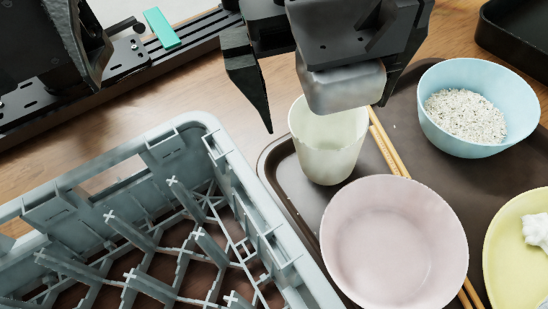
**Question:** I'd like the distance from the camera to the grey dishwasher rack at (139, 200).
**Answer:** ~35.1 cm

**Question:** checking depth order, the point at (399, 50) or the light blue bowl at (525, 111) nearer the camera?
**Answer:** The point at (399, 50)

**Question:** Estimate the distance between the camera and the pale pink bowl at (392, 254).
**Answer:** ~32.6 cm

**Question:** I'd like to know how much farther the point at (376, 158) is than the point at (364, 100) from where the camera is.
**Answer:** ~20.5 cm

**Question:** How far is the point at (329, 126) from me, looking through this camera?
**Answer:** ~37.6 cm

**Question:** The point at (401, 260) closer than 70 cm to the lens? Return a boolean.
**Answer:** True

